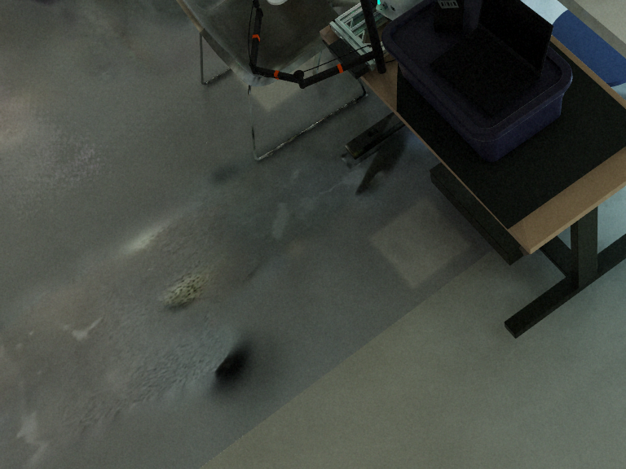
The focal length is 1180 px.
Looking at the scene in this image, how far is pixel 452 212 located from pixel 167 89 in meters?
1.466

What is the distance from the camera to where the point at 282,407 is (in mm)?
4474

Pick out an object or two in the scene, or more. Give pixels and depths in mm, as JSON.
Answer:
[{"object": "furniture", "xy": [221, 32], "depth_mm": 4823}, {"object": "small black box", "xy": [447, 23], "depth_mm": 3940}, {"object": "dark plastic container", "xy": [410, 43], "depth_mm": 3980}]

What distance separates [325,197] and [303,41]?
644 millimetres

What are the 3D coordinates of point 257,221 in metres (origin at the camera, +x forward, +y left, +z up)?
(4.889, 0.231, 0.052)

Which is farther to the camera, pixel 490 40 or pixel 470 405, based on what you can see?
pixel 470 405

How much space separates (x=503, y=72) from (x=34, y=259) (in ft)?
7.409

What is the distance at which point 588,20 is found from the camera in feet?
13.357

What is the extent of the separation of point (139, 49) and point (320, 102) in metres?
0.950

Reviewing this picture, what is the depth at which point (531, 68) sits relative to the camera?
12.451 ft

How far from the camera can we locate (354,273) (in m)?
4.681

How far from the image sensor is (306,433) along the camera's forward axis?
4.405 metres

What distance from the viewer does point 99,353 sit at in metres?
4.745

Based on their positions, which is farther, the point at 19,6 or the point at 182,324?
the point at 19,6

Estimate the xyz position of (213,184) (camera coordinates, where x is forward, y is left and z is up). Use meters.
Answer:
(5.022, 0.425, 0.213)

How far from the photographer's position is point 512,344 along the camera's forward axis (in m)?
4.405

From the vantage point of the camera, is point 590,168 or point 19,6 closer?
point 590,168

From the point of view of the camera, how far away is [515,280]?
4526 mm
